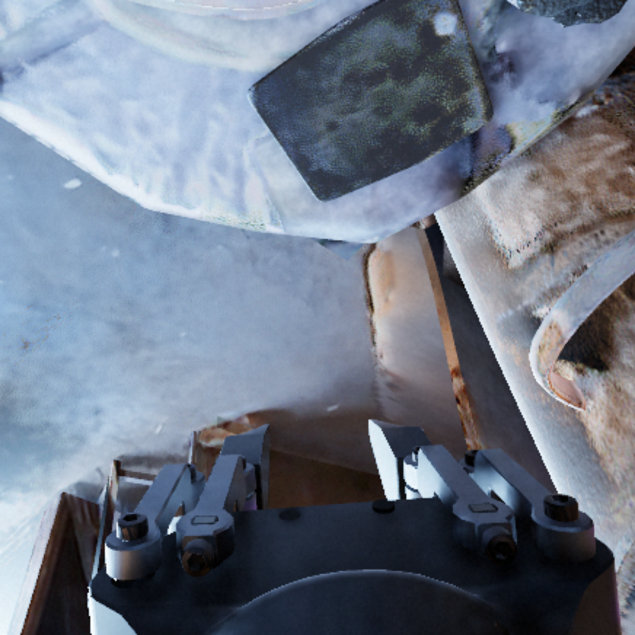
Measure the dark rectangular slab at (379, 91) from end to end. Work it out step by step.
Actual span ~ 14.7 cm
Endpoints: (278, 145), (471, 44)
Apparent span = sqrt((471 - 278)**2 + (145 - 44)**2) = 218 px
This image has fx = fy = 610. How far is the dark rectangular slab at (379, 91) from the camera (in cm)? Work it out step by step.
Distance from the camera = focal length * actual span / apparent span = 610 * 14.7 / 218 = 41.1 cm
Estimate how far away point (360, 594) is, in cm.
7.7
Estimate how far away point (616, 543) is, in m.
0.318
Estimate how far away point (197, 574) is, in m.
0.106
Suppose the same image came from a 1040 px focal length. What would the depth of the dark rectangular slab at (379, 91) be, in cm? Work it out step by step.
Distance from the camera = focal length * actual span / apparent span = 1040 * 14.7 / 218 = 70.1 cm
